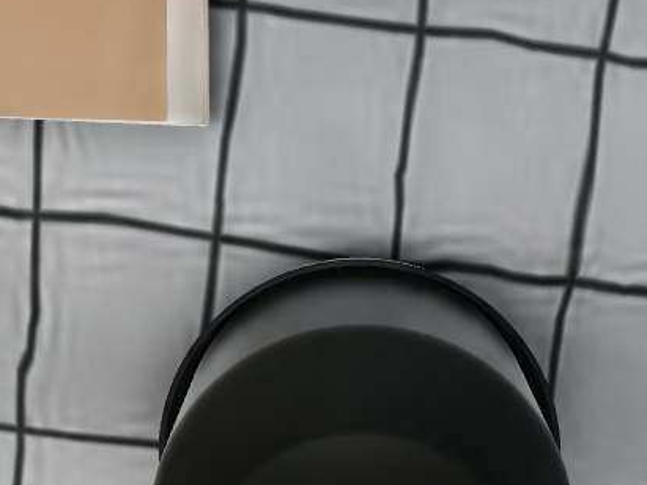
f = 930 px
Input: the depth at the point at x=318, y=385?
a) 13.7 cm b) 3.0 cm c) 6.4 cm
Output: a
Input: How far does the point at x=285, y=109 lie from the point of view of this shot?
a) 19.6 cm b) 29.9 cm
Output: a
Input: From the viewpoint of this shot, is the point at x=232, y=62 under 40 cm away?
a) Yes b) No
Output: a
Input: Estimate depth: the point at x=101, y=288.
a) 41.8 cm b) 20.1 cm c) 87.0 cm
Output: b
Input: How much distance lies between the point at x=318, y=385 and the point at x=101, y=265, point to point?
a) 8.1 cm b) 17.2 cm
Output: a
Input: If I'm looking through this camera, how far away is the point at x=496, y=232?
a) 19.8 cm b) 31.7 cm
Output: a
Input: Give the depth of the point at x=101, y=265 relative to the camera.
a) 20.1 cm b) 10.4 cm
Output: a
